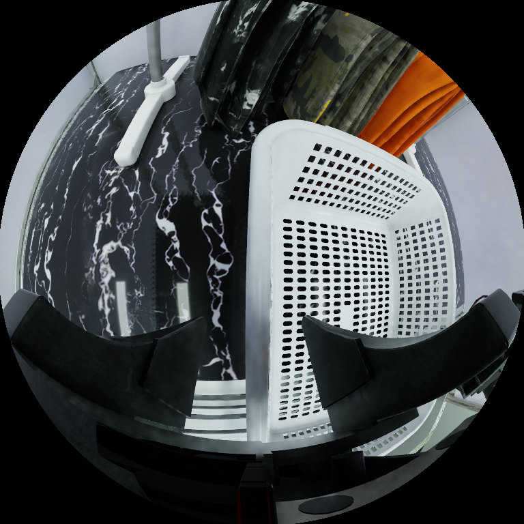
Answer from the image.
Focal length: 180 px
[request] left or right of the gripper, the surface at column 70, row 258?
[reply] left
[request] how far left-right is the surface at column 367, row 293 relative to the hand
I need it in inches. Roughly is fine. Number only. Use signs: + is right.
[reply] 6
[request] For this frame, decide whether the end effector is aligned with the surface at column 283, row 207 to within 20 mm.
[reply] No
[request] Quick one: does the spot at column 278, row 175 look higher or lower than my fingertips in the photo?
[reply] Higher
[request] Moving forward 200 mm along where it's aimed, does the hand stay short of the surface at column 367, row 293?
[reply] No
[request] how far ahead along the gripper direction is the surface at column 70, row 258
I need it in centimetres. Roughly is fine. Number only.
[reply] 5
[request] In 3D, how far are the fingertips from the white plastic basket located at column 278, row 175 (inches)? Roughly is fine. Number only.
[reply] 5
